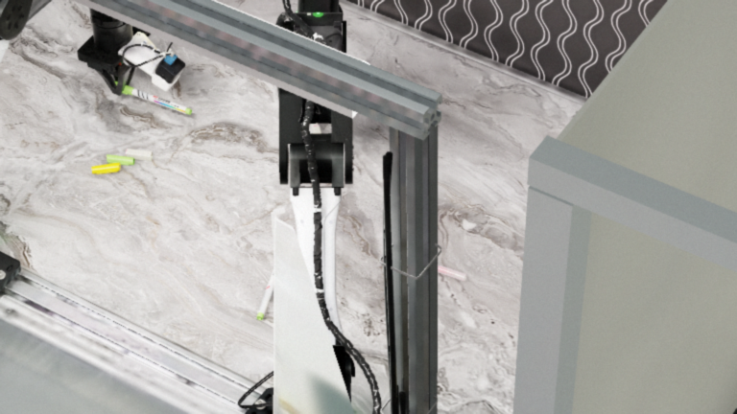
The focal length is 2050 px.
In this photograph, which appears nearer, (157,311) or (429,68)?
(157,311)

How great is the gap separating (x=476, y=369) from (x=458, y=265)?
18.8 centimetres

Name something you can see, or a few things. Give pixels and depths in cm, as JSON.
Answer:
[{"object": "white pen", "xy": [185, 109], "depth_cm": 301.7}]

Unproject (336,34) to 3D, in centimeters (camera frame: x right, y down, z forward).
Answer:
(-4.2, -22.3, 265.6)

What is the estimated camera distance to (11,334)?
275.4 cm

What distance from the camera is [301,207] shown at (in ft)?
8.23

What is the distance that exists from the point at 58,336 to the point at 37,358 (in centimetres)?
4.5

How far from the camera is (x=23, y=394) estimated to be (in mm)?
2682

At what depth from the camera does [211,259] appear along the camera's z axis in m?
2.85

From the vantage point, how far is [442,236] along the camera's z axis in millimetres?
2883

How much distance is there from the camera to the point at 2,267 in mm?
2810

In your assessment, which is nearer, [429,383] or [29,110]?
[429,383]

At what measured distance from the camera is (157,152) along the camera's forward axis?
3.01 m

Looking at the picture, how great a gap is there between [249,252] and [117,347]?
0.24 meters

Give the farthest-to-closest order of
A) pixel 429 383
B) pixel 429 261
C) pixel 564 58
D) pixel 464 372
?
1. pixel 564 58
2. pixel 464 372
3. pixel 429 383
4. pixel 429 261

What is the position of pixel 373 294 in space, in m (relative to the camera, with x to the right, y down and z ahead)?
(0.007, 0.120, 2.806)

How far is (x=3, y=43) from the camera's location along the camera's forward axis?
2.69 metres

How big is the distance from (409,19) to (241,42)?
1.52 meters
